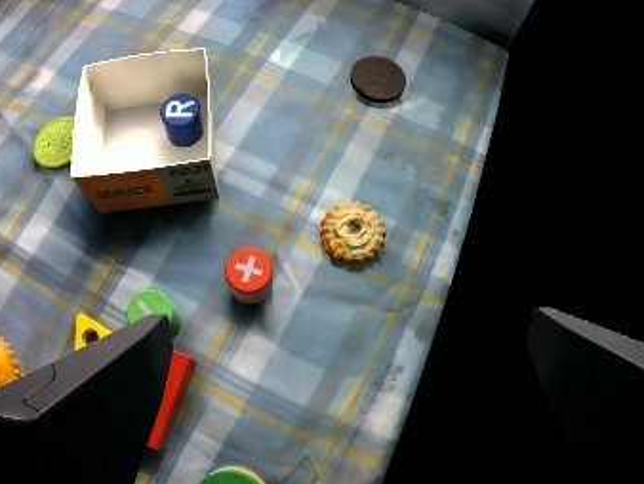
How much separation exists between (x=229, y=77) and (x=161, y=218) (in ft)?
0.415

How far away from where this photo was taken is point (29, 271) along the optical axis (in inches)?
11.61

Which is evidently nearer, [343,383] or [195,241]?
[343,383]

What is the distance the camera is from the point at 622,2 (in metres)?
0.437

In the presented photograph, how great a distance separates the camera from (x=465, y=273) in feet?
3.704

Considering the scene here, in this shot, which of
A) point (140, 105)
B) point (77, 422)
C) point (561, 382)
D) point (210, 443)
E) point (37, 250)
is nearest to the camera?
point (77, 422)

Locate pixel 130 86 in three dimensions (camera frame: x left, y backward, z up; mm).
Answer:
(139, -322, 112)

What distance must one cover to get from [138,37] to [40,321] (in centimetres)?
24.5

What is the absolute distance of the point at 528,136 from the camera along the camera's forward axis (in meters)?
0.709

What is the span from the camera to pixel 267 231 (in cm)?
32.1

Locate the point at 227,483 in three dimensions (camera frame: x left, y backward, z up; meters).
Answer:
(0.051, -0.236, -0.129)

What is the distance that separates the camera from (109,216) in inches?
12.36

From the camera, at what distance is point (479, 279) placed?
44.39 inches

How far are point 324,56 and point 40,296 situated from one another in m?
0.283

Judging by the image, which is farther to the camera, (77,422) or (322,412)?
(322,412)

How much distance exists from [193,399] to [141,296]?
0.231 feet

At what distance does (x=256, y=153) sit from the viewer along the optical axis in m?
0.340
